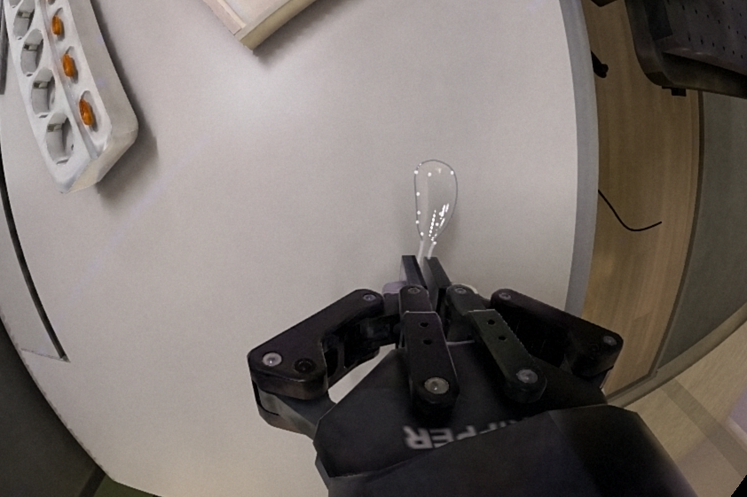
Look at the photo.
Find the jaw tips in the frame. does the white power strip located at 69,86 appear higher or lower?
higher

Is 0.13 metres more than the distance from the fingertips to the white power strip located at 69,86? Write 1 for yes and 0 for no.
0

